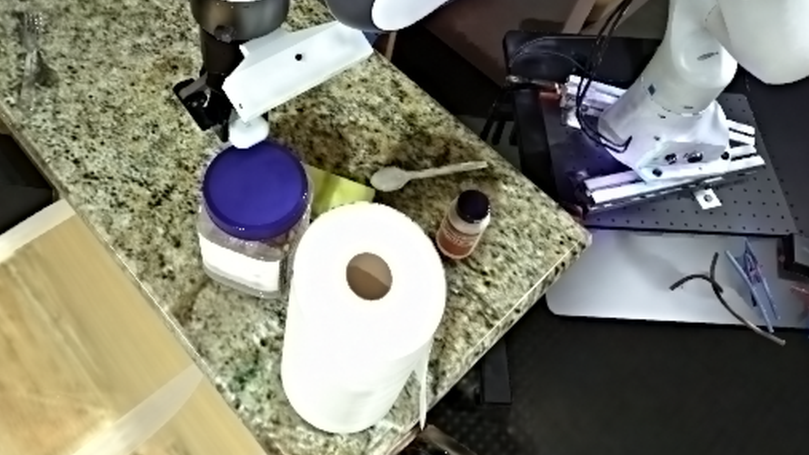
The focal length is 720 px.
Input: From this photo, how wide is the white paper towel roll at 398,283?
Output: about 13.8 cm
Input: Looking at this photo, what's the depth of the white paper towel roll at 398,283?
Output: about 60.7 cm
